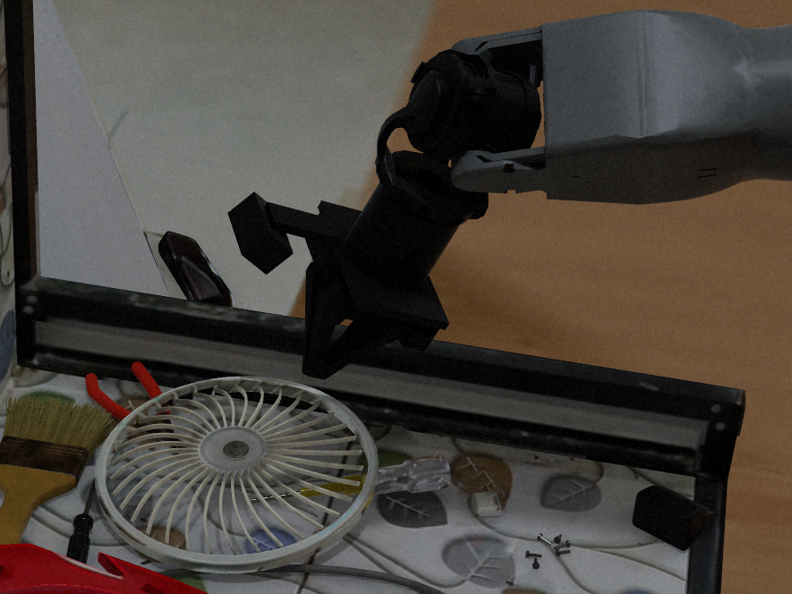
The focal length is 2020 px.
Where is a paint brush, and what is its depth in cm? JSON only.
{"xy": [46, 429], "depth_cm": 140.6}
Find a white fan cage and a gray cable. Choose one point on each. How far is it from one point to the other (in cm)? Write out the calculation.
White fan cage: at (212, 455), depth ≈ 136.6 cm
Gray cable: at (294, 567), depth ≈ 131.9 cm
Difference in the image plane ≈ 9.0 cm
Depth difference = 136.6 - 131.9 = 4.7 cm
Total distance = √(difference in the image plane² + depth difference²) = √(9.0² + 4.7²) = 10.2 cm
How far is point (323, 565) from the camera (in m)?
1.32
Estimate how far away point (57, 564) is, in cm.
116.9
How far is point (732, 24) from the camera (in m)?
1.20
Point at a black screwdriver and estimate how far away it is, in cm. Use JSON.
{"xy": [81, 522], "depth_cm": 132.9}
